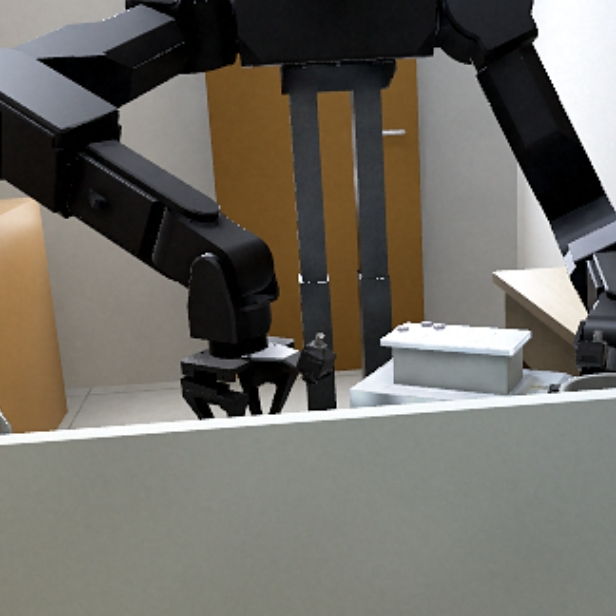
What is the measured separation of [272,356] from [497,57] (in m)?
0.605

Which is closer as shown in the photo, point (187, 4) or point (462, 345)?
point (462, 345)

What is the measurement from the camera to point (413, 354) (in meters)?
1.126

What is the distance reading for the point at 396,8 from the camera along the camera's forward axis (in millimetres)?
1213

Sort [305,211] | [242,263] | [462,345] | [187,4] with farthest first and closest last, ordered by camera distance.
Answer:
1. [305,211]
2. [187,4]
3. [462,345]
4. [242,263]

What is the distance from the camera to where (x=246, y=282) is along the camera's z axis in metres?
0.850

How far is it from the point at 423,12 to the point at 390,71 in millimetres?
101

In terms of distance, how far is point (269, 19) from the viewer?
121.2 centimetres

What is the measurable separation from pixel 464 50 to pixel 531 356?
0.913m

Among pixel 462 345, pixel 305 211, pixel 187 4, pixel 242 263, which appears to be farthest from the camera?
pixel 305 211

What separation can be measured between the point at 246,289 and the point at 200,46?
0.492m

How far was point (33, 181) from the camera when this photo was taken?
92.9 cm

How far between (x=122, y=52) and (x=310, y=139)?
0.367 metres

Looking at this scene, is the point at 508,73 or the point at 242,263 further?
the point at 508,73

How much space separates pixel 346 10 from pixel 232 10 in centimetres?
15.0

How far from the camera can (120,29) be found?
1.115 meters

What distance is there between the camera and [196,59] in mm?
1227

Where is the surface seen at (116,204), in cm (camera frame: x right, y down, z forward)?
(-18.2, -9.9, 89.5)

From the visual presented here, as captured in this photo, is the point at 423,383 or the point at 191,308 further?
the point at 423,383

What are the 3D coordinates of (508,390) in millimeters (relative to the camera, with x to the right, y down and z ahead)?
(237, 98, 1085)

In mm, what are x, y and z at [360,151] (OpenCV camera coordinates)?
(78, -233, 1382)

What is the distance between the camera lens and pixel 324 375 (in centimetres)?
84.4

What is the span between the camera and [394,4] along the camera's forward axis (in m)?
1.212
